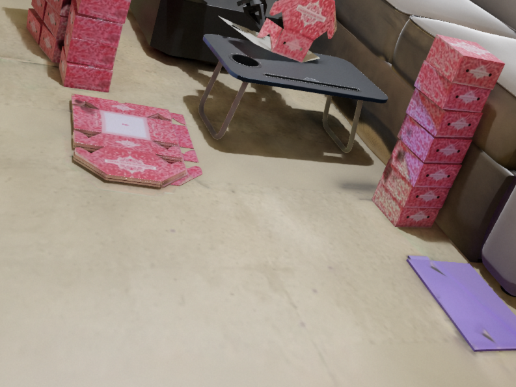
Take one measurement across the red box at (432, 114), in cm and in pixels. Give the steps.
Physical span ≈ 19.9 cm
Opposite edges: (408, 105), (475, 130)
Span in pixels = √((475 − 408)² + (130 − 105)²) = 72 px
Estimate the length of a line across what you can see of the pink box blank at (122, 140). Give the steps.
Physical span ≈ 29.5 cm
Opposite edges: (73, 132), (180, 150)
Span in pixels = √((180 − 73)² + (150 − 132)²) = 109 px
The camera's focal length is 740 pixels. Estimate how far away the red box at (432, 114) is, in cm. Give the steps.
Depth = focal length × physical span / span in pixels = 740 × 19.9 / 72 = 204.5 cm
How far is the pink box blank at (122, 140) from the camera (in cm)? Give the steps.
Depth = focal length × physical span / span in pixels = 740 × 29.5 / 109 = 200.3 cm
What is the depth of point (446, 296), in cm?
189.7
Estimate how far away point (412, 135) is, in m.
2.074
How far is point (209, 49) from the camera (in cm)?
268.4
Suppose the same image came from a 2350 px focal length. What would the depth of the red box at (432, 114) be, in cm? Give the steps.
Depth = focal length × physical span / span in pixels = 2350 × 19.9 / 72 = 649.5 cm
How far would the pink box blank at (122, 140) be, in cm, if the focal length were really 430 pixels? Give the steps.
Depth = focal length × physical span / span in pixels = 430 × 29.5 / 109 = 116.4 cm
